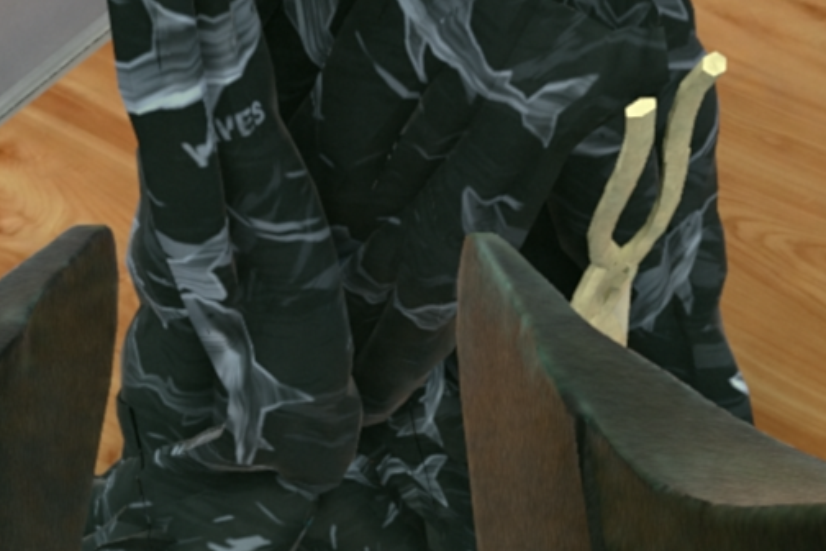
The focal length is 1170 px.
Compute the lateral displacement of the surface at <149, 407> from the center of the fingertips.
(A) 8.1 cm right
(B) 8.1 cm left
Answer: B
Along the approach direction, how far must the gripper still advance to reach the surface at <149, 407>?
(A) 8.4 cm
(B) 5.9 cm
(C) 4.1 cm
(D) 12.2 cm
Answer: D
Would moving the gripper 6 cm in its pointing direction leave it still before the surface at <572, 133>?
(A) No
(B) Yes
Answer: B
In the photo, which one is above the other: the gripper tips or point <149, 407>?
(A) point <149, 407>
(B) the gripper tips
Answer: B
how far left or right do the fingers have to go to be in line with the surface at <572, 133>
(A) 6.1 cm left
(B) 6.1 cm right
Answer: B
